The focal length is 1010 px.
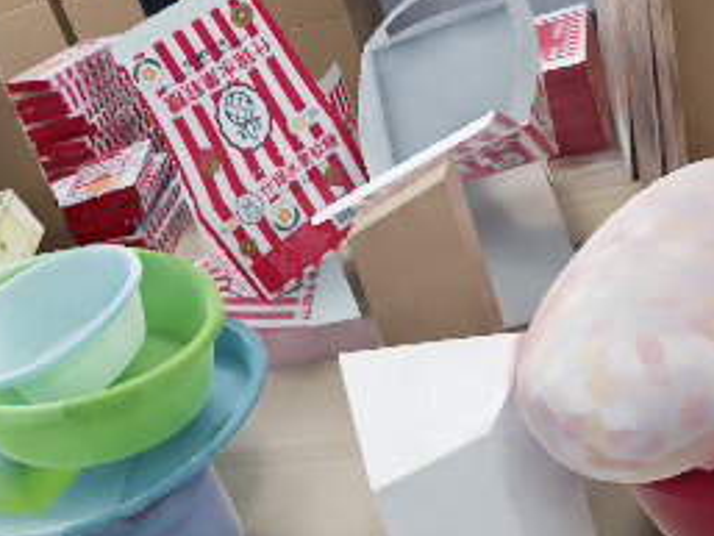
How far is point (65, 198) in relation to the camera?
62.62 inches

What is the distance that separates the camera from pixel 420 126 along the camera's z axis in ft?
4.396

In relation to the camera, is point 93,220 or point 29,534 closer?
point 29,534

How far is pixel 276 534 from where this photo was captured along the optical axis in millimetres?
1000

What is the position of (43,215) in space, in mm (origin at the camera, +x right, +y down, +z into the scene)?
(-470, -79, 1479)

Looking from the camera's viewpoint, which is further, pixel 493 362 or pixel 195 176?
pixel 195 176

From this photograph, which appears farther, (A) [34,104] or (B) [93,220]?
(A) [34,104]

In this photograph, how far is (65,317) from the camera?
100.3 cm

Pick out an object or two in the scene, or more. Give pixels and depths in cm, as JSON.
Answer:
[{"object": "open striped display box", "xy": [459, 87], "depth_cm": 132.5}, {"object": "green basin", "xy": [168, 398], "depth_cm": 86.8}, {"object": "upright brown box", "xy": [415, 234], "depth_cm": 95.6}]

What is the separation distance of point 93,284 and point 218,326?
7.23 inches

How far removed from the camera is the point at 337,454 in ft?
3.542

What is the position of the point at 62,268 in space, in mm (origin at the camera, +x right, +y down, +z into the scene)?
(-298, 0, 1005)

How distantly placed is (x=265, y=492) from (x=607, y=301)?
0.515 meters

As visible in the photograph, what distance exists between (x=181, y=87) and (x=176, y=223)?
0.528 m

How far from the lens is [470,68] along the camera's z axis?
1.321 metres

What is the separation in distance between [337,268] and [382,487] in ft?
2.182

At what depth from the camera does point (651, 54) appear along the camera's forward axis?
1108 mm

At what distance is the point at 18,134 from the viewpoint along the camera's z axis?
55.52 inches
